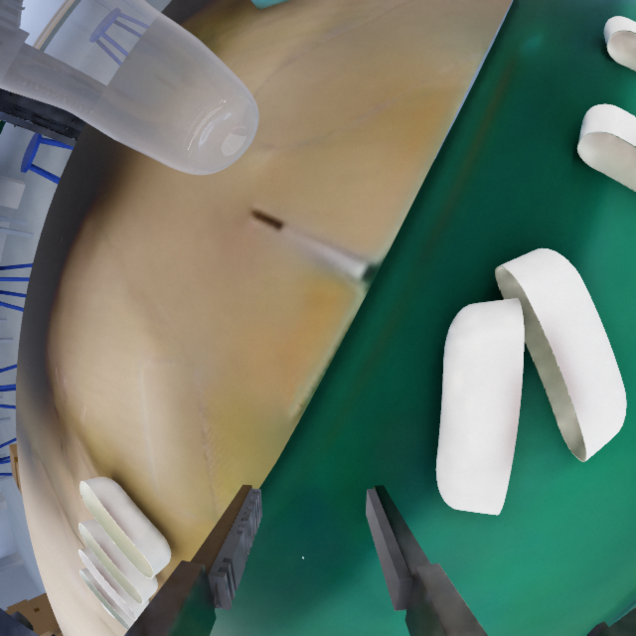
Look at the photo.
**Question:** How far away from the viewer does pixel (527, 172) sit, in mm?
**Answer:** 143

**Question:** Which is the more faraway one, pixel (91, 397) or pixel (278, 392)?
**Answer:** pixel (91, 397)

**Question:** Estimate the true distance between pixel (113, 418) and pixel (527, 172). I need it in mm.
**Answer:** 367

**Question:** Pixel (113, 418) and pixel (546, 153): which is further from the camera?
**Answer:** pixel (113, 418)

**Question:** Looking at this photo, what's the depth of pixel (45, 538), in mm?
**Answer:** 391

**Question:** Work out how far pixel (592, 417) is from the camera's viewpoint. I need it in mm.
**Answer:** 101

